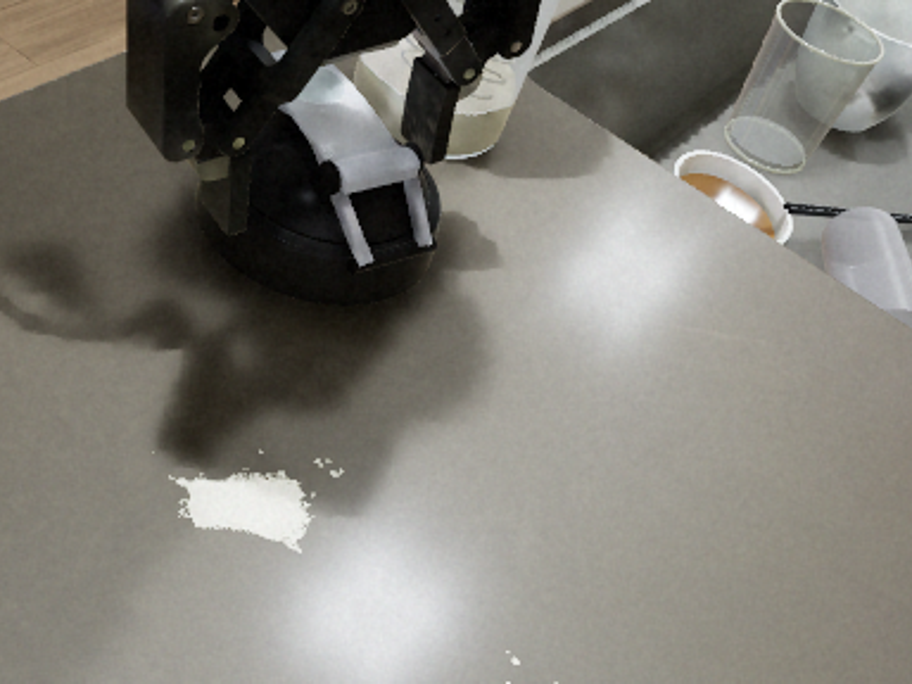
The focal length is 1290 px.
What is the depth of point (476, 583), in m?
0.411
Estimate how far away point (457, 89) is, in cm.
45.8
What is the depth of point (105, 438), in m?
0.411
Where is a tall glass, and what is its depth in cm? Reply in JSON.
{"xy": [813, 77], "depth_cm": 94.2}
